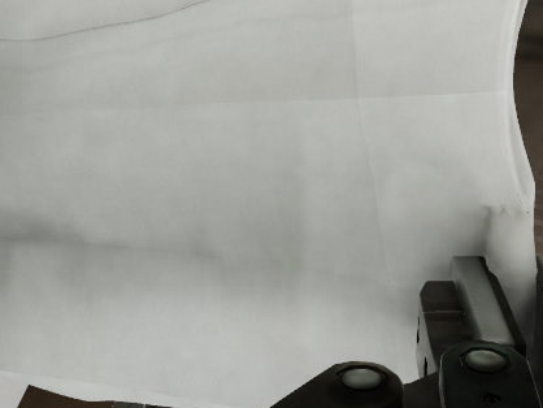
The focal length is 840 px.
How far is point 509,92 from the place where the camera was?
6.37 inches

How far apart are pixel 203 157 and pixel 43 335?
82 mm

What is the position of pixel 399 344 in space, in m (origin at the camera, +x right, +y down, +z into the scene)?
(0.027, 0.030, 0.179)

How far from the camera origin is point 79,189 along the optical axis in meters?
0.21

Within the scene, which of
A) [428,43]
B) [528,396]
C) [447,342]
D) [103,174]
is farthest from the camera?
[103,174]

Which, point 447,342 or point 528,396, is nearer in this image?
point 528,396

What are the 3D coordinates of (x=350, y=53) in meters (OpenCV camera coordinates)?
(0.016, -0.030, 0.168)

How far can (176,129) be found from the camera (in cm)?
19.1

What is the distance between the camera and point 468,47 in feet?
0.53

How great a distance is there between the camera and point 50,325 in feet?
0.77

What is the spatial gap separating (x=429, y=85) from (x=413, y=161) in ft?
0.05

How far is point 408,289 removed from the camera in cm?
17.3

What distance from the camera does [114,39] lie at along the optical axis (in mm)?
194

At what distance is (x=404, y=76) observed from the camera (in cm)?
16.3

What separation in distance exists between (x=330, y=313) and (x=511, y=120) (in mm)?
60

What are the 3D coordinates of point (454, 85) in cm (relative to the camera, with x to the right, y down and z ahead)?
(3.4, -2.2, 15.9)

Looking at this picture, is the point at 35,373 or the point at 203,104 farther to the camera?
the point at 35,373

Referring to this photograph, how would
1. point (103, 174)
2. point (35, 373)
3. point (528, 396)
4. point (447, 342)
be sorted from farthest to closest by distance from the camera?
point (35, 373), point (103, 174), point (447, 342), point (528, 396)

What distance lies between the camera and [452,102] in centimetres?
15.8

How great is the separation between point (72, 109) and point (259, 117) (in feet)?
0.16

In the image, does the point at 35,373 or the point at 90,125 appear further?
the point at 35,373

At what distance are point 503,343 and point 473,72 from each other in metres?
0.06

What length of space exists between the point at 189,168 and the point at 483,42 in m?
0.07
